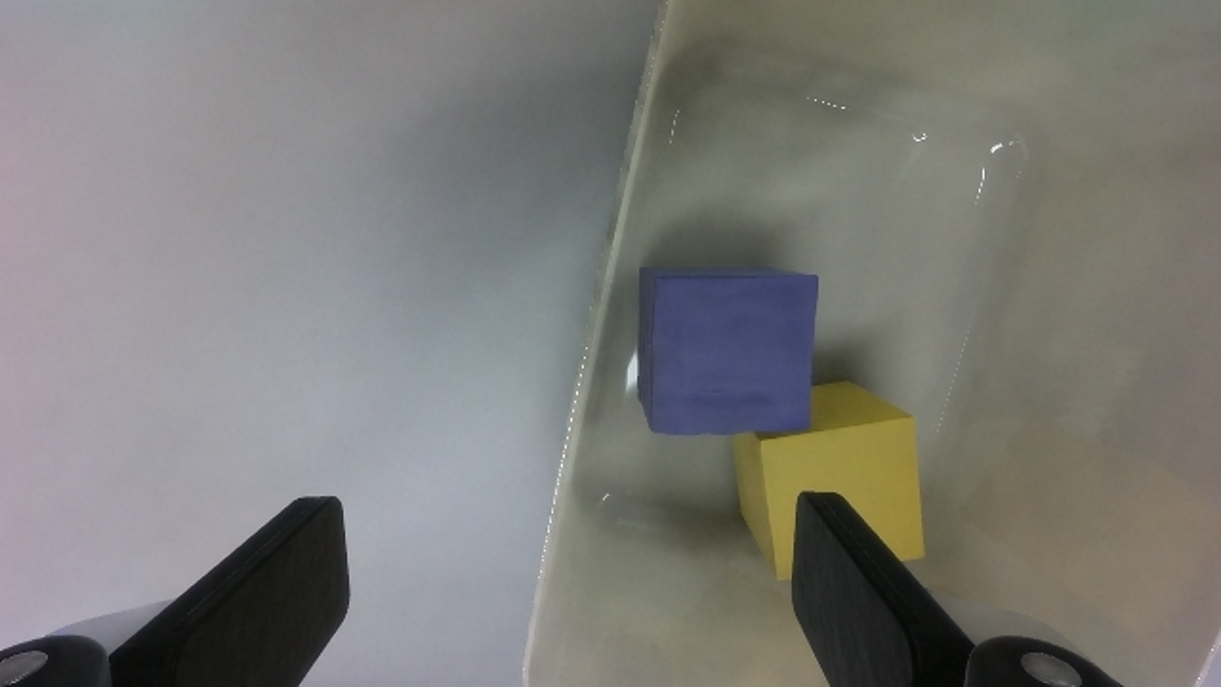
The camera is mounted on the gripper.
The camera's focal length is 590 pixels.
required jaw opening for the purple cube (inches): 3.0
the purple cube distance to camera (inches): 8.6
